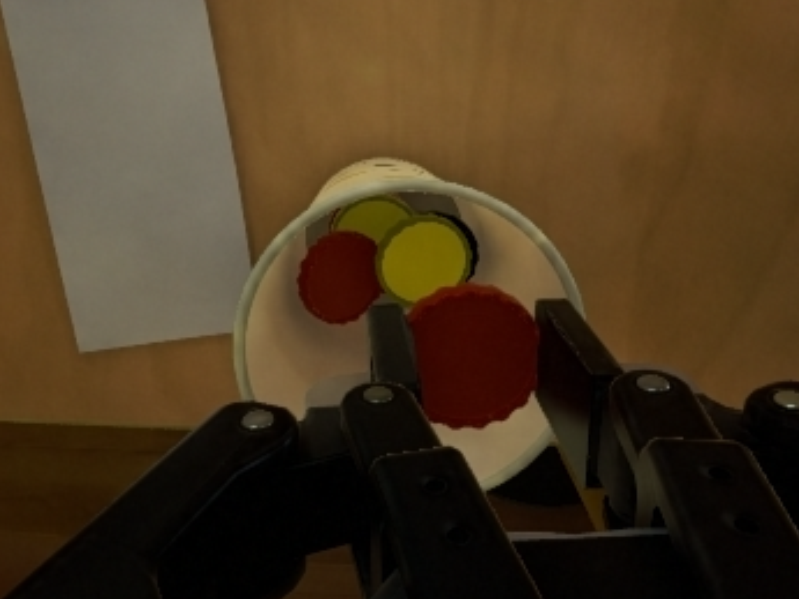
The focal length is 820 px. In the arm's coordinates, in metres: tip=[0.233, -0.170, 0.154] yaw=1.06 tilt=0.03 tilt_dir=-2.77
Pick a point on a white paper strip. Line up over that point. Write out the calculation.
White paper strip: at (151, 68)
Spot straight below the gripper: (424, 224)
Offset right in the picture ≈ -0.094 m
Offset up in the picture ≈ 0.048 m
Picture right, in the arm's axes = (cos(yaw), sin(yaw)) = (cos(1.06), sin(1.06)) = (0.489, 0.872)
Picture up, in the arm's axes = (-sin(yaw), cos(yaw)) = (-0.872, 0.489)
Move = offset right × picture right + offset up × picture up = -0.094 × (0.489, 0.872) + 0.048 × (-0.872, 0.489) = (-0.088, -0.058) m
Target = tip + move = (0.233, -0.170) + (-0.088, -0.058) = (0.145, -0.228) m
Length of the move = √((-0.088)² + (-0.058)²) = 0.105 m
Lined up to begin with (within 0.02 m)? 0.105 ≥ 0.02, so no
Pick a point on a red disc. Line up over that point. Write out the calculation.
Red disc: at (343, 292)
Spot straight below the gripper: (424, 224)
Offset right in the picture ≈ -0.027 m
Offset up in the picture ≈ -0.022 m
Picture right, in the arm's axes = (cos(yaw), sin(yaw)) = (cos(1.06), sin(1.06)) = (0.489, 0.872)
Picture up, in the arm's axes = (-sin(yaw), cos(yaw)) = (-0.872, 0.489)
Move = offset right × picture right + offset up × picture up = -0.027 × (0.489, 0.872) + (-0.022) × (-0.872, 0.489) = (0.006, -0.034) m
Target = tip + move = (0.233, -0.170) + (0.006, -0.034) = (0.239, -0.204) m
Length of the move = √(0.006² + (-0.034)²) = 0.035 m
Lined up to begin with (within 0.02 m)? 0.035 ≥ 0.02, so no
